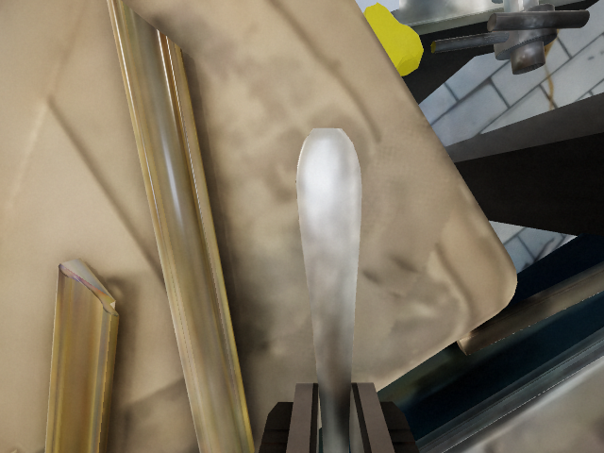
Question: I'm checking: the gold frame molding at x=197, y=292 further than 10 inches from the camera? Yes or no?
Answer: No

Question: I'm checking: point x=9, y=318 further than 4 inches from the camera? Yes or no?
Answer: Yes

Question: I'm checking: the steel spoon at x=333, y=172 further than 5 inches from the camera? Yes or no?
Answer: No

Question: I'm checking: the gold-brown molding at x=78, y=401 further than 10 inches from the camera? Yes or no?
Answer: No

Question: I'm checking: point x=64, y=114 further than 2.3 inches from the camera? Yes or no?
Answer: Yes

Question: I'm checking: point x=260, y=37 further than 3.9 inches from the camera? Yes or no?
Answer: Yes

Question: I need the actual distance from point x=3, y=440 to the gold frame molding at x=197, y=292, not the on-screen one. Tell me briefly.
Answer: Measured in 3D, the distance from point x=3, y=440 to the gold frame molding at x=197, y=292 is 5.2 inches.

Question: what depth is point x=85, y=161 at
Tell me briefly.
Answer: From the viewpoint of this photo, point x=85, y=161 is 5.7 inches away.

